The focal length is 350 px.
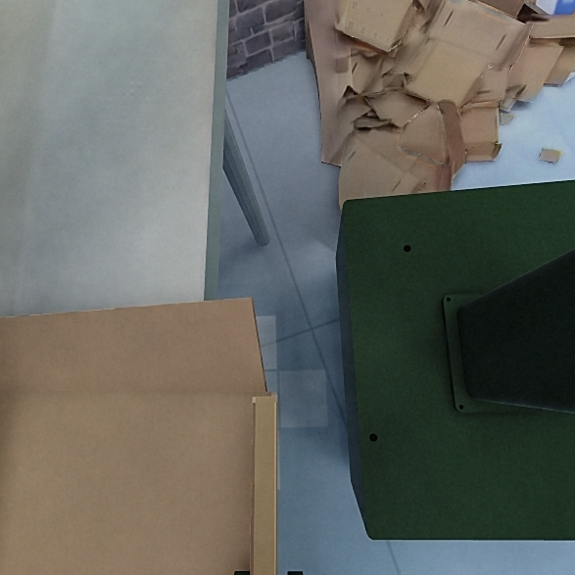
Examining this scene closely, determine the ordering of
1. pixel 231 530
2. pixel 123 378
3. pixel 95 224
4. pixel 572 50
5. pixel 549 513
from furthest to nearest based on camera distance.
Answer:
pixel 572 50 → pixel 549 513 → pixel 95 224 → pixel 123 378 → pixel 231 530

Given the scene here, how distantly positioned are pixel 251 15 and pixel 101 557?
1.162 metres

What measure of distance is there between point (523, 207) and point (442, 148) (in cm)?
41.0

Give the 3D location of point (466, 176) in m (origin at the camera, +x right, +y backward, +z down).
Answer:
(0.475, -0.970, -0.285)

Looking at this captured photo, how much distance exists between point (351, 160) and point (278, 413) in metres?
0.685

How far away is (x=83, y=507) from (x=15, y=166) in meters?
0.180

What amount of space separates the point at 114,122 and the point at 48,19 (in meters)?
0.085

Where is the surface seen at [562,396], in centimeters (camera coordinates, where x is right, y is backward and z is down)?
(24.8, -30.9, 10.0)

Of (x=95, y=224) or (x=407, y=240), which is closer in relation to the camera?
(x=95, y=224)

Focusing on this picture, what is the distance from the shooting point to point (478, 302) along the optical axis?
47.2 centimetres

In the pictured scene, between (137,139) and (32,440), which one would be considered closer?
(32,440)

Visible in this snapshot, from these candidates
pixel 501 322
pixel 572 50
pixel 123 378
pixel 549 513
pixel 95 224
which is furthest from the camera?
pixel 572 50

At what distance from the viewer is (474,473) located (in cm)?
49.1

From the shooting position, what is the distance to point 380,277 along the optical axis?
1.906 ft

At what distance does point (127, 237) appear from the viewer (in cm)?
18.0

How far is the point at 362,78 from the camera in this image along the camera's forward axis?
3.142ft

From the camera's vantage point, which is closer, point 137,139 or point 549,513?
point 137,139

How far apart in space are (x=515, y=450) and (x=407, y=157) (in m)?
0.751

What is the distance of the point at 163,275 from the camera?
0.566 ft

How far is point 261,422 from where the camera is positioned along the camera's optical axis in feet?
0.275

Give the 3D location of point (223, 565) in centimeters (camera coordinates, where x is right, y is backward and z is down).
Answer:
(-2.2, -11.0, 9.6)

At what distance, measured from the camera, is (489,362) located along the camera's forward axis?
0.442 meters

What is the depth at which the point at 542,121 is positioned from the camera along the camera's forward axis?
99.1 cm
